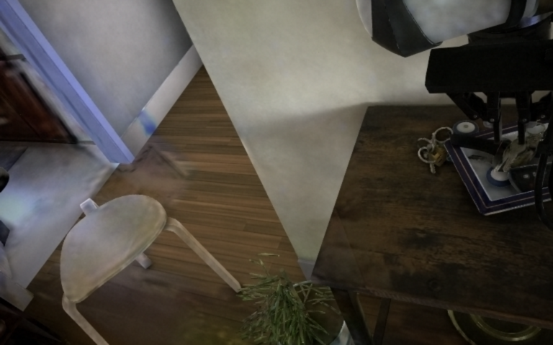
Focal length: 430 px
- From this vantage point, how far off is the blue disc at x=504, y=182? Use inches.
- 22.8 inches
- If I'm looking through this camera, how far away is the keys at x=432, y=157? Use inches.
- 25.9 inches
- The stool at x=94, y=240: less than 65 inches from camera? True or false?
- true
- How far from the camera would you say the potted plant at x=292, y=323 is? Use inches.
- 37.0 inches
